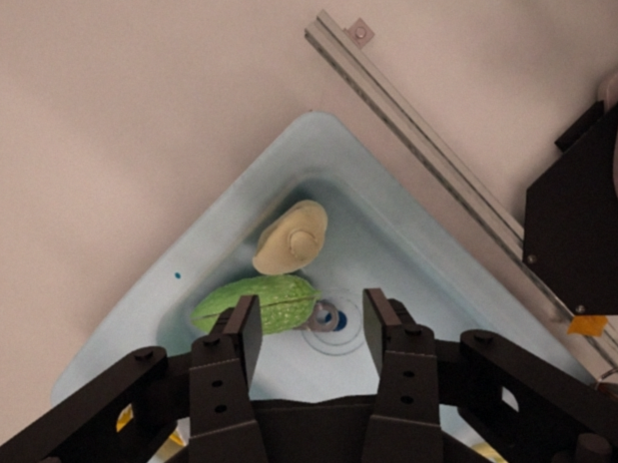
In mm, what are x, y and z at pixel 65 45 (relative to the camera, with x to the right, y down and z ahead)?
(-198, -151, 305)

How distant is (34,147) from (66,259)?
0.10 m

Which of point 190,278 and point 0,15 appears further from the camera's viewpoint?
point 0,15

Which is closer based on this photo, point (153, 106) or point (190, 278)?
point (190, 278)

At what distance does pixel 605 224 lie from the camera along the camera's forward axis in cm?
31.3

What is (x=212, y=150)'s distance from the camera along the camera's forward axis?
1.047 ft

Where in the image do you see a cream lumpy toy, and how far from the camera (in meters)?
(276, 257), 0.216 meters

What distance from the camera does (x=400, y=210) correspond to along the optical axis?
0.757ft

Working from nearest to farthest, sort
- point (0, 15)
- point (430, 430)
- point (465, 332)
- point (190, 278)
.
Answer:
point (430, 430) → point (465, 332) → point (190, 278) → point (0, 15)

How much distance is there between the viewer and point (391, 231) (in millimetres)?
244

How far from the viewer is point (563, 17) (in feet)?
1.02

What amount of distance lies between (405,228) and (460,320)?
123mm

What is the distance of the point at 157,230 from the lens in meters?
0.33

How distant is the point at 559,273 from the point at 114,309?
348mm

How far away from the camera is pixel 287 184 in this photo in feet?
0.75

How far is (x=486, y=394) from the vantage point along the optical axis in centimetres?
10.2

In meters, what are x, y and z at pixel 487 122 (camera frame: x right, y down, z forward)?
(0.151, -0.092, 0.322)

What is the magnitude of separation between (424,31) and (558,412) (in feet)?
1.02
